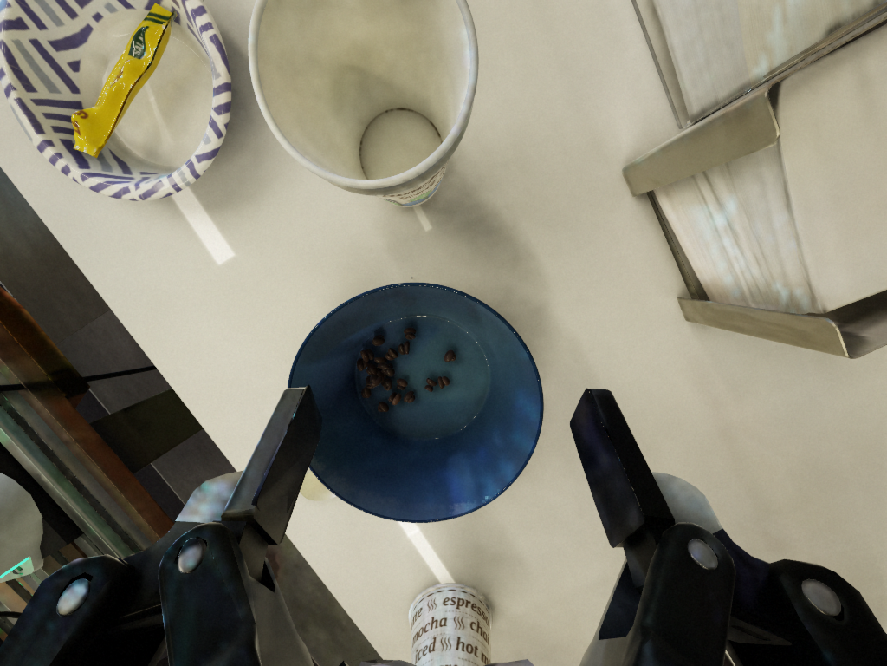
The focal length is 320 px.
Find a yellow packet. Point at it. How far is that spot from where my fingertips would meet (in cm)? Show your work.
Where the fingertips would meet: at (446, 373), depth: about 11.4 cm
Yellow packet: at (94, 122), depth: about 21.2 cm
Ahead = object depth - fingertip depth = 21.2 - 11.4 = 9.8 cm
Right of the fingertips: about -23.5 cm
Down from the fingertips: about -15.5 cm
Straight-line distance = sqrt(ahead^2 + right^2 + down^2) = sqrt(9.8^2 + (-23.5)^2 + (-15.5)^2) = 29.8 cm
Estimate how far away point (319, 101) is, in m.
0.17
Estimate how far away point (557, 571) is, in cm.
32.1
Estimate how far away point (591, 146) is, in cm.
24.1
